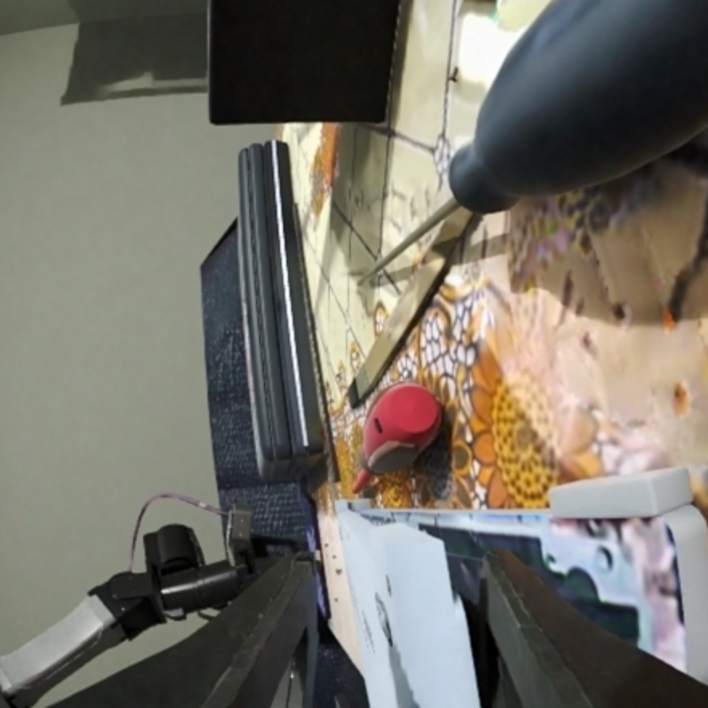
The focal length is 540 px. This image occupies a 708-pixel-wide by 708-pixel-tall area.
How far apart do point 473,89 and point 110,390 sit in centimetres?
172.3

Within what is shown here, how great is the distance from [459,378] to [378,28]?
0.156 m

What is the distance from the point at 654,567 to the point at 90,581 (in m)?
1.851

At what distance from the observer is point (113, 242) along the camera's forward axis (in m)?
1.723

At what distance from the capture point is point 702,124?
59mm

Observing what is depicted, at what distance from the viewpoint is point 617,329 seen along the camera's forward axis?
0.104 m

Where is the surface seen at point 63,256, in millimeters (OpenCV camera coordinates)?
(-1024, -328, 1677)

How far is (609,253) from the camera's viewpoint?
10.4cm

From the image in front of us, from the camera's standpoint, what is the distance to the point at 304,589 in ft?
0.271

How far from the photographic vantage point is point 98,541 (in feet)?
5.086

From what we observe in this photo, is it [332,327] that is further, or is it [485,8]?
[332,327]

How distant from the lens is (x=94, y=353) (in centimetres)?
165.1

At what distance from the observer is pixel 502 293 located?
0.500 ft

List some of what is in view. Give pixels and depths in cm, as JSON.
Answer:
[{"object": "closed black laptop", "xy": [253, 296], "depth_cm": 55.1}, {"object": "long flat strip", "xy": [436, 256], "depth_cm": 19.2}, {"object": "long screwdriver", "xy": [597, 68], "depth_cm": 5.8}, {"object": "red screwdriver", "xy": [414, 425], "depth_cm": 19.2}]

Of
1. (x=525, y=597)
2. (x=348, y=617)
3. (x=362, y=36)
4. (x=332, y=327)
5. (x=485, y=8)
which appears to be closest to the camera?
(x=525, y=597)

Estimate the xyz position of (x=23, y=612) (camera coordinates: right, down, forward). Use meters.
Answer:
(-1.128, 0.881, 1.443)

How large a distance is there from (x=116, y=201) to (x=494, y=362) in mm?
1902

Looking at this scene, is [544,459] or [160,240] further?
[160,240]
